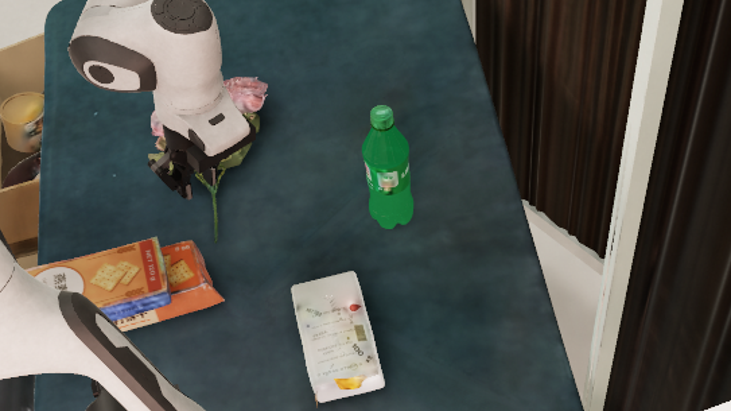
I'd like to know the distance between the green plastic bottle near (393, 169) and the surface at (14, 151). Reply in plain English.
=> About 1.21 metres.
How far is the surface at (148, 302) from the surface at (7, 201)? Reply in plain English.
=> My estimate is 0.80 metres.
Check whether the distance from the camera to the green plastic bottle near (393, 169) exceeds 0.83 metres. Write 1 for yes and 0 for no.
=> 1
